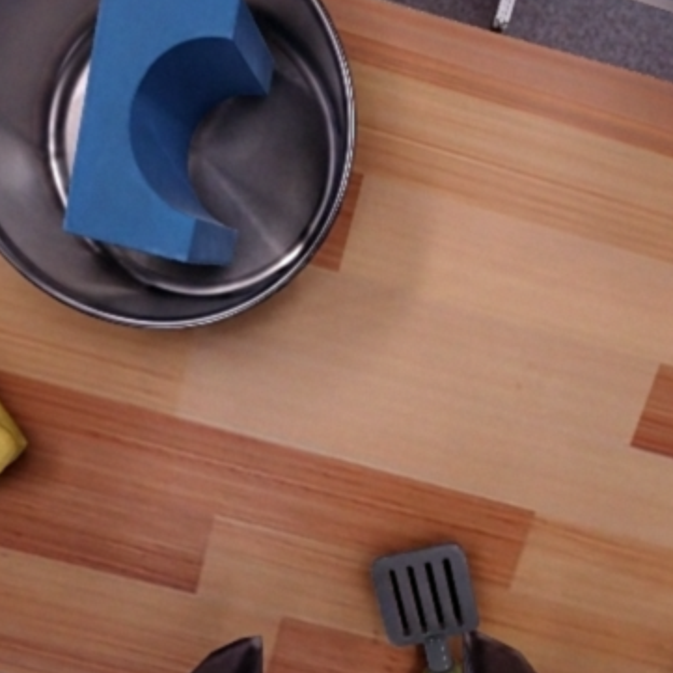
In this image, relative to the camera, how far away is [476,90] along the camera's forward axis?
0.120 meters

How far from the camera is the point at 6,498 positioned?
157 millimetres

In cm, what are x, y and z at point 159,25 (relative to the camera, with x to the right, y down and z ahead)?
(-3.8, -6.9, 9.7)

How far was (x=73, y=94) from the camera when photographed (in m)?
0.133

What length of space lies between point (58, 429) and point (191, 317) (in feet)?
0.250

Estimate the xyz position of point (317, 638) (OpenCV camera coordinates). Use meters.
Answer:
(-0.005, 0.107, 0.153)

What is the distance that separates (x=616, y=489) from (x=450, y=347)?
7.6 centimetres

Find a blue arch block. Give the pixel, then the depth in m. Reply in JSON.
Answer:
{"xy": [151, 112], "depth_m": 0.108}

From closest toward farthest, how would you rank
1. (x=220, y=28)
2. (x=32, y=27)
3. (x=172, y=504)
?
(x=220, y=28), (x=32, y=27), (x=172, y=504)

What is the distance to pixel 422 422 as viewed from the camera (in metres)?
0.137

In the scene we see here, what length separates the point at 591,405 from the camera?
0.130 m

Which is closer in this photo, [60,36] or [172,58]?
[172,58]

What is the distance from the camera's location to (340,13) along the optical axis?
122 mm

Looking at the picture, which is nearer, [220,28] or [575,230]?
[220,28]

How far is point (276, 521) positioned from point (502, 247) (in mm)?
118

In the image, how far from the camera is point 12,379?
151 millimetres

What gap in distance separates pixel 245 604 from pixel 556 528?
0.366ft

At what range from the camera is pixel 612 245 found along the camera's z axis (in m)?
0.122
